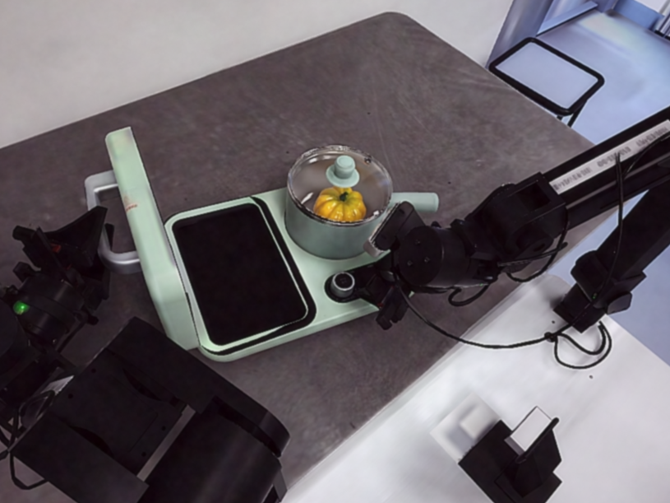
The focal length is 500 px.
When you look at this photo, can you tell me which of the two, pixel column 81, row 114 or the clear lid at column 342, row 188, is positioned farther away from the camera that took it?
pixel column 81, row 114
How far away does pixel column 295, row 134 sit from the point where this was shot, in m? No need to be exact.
1.01
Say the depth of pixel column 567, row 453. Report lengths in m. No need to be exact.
0.69
